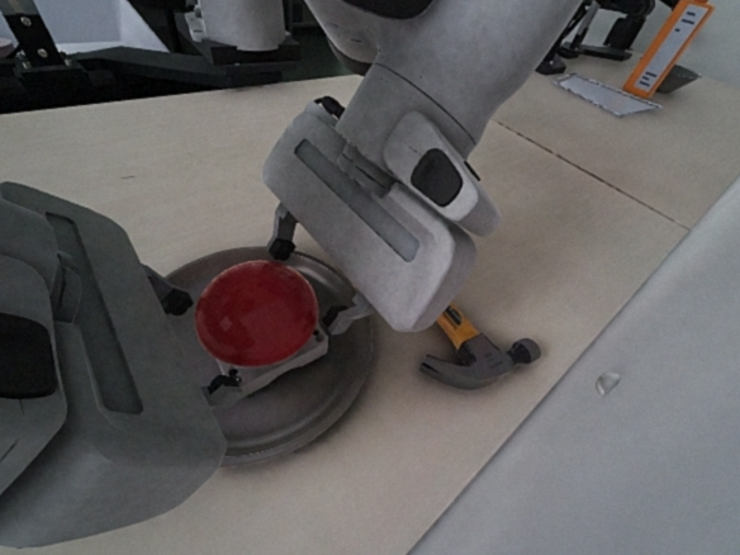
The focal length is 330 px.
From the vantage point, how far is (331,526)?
20.7 cm

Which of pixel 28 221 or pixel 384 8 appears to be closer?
pixel 28 221

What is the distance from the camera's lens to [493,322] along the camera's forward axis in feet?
1.104

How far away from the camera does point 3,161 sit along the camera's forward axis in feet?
1.284

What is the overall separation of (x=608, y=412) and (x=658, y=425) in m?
0.044

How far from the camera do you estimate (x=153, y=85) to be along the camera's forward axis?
2.145 ft

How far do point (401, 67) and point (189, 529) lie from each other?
300 mm

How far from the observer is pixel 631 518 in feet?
0.221

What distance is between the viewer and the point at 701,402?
8.3 cm

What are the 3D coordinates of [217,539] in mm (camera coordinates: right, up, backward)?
(-92, -158, -195)

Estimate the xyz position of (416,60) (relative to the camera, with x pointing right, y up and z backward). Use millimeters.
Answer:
(26, 121, -185)

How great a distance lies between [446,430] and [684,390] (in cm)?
18.7

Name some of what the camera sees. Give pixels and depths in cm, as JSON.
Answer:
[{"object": "red button", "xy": [250, 306], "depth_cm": 22.1}, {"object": "orange rectangular slab", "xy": [653, 62], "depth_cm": 93.2}]

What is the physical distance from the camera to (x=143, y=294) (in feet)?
0.653

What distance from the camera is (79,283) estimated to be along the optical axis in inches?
5.77

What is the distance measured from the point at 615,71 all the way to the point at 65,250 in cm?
158.3

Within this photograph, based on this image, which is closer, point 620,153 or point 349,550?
point 349,550

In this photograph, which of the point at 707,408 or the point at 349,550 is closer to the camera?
the point at 707,408
